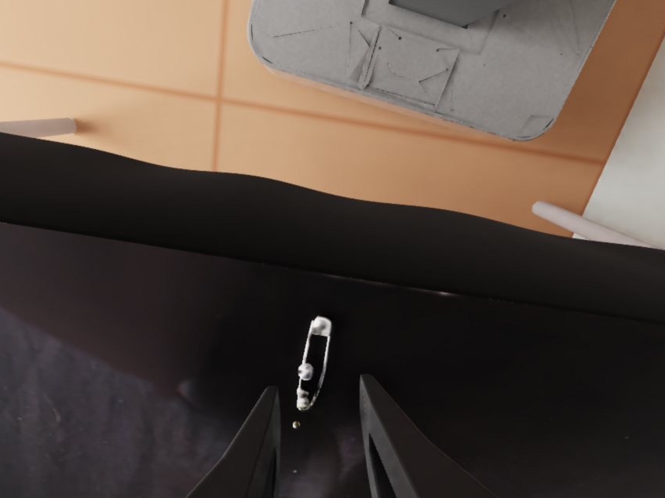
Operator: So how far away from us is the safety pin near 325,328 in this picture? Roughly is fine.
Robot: I'd say 11cm.
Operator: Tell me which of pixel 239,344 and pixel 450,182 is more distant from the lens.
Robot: Pixel 450,182, I'd say.
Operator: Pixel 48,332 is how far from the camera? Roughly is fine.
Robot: 10cm.
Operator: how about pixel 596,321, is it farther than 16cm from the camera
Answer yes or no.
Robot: No
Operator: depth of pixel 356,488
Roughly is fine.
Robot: About 14cm from the camera.
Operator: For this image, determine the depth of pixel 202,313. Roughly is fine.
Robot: Looks like 11cm.
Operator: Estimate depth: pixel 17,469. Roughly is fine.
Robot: Roughly 12cm from the viewpoint.
